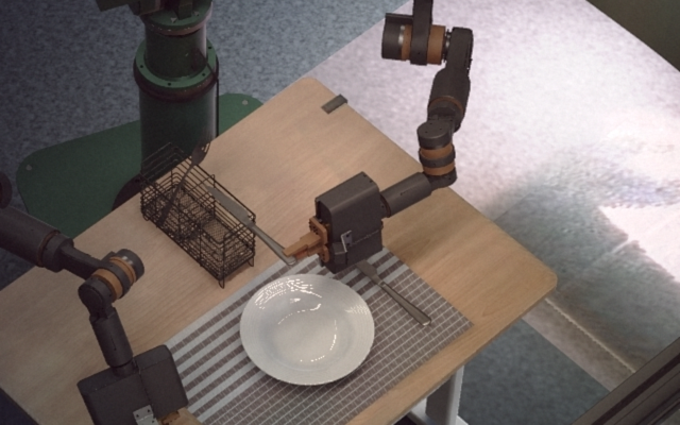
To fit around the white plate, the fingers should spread 0.2m.
